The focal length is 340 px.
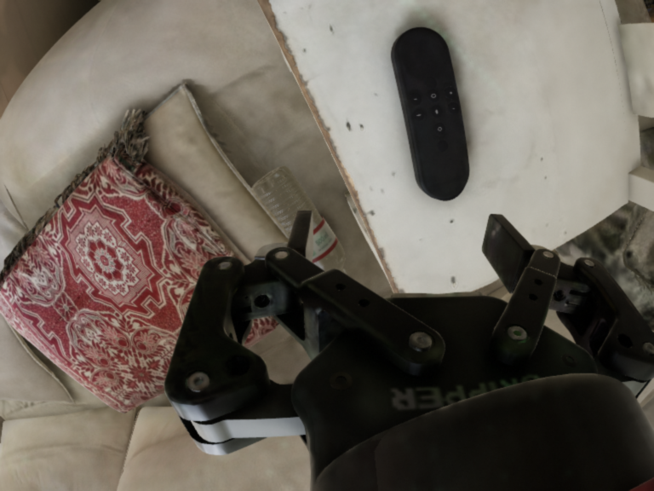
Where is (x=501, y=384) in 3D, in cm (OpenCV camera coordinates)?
(4.0, 3.2, 6.6)

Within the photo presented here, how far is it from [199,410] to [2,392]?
0.96m

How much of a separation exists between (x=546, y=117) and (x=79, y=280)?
0.58 meters

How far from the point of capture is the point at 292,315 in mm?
118

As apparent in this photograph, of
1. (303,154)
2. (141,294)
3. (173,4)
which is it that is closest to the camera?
(173,4)

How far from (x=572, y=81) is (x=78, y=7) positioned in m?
1.16

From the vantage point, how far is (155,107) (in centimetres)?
39.3

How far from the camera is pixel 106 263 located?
386mm

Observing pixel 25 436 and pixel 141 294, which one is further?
pixel 25 436

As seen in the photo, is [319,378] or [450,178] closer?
[319,378]

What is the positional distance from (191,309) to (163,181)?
1.149 ft

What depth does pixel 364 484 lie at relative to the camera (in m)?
0.04

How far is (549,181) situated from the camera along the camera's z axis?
226 mm

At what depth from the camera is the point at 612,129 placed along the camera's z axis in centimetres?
21.0

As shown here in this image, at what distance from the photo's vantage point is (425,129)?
7.45 inches

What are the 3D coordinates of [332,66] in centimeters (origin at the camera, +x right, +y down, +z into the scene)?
(0.3, -10.8, 18.3)

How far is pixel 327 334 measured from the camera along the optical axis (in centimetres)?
10.0
